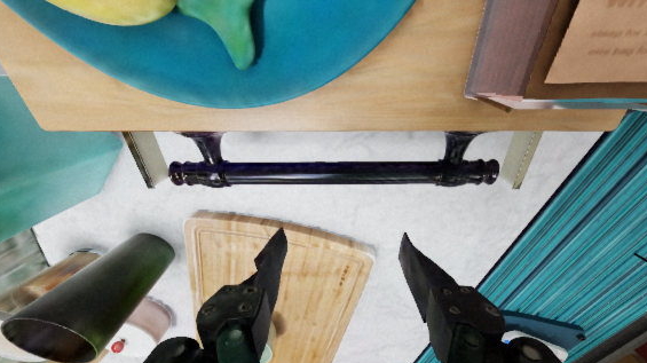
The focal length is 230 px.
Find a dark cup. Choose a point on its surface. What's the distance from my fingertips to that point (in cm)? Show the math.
Where the fingertips would meet: pixel (342, 234), depth ≈ 17.5 cm
Dark cup: pixel (94, 301), depth ≈ 27.4 cm
Ahead = object depth - fingertip depth = 27.4 - 17.5 = 9.9 cm
Right of the fingertips ≈ -29.0 cm
Down from the fingertips ≈ 9.1 cm
Distance = √(ahead² + right² + down²) = √(9.9² + (-29.0)² + 9.1²) = 32.0 cm
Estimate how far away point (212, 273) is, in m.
0.40
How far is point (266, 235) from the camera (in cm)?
35.7
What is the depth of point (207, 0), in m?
0.11
